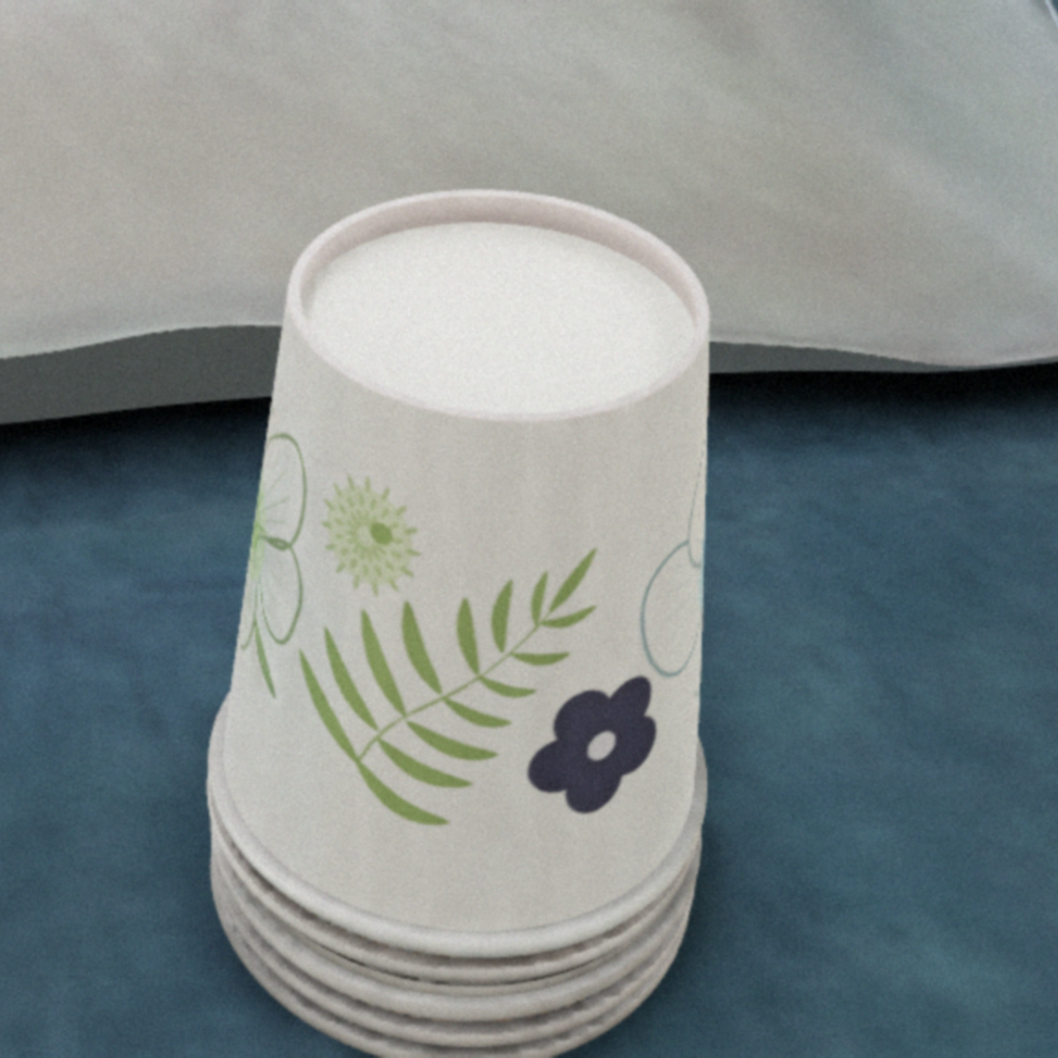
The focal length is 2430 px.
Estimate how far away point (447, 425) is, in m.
0.284
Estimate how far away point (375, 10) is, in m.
0.481
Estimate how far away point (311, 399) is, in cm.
29.6
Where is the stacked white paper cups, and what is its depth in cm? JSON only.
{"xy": [439, 419], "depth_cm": 28.4}
